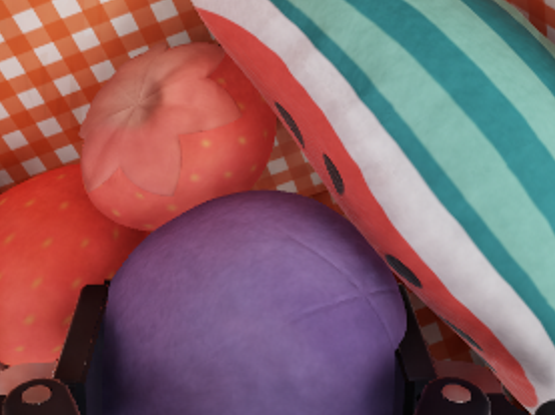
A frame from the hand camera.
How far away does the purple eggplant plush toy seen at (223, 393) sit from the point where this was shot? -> 15.3 cm
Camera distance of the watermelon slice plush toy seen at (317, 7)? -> 14.0 cm
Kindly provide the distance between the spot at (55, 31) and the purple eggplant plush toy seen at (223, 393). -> 9.6 cm
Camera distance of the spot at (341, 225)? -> 16.6 cm
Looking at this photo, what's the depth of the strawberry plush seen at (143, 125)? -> 16.7 cm
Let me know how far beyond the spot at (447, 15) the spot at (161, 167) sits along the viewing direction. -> 3.2 cm
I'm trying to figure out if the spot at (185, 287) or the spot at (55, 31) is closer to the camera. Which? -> the spot at (185, 287)
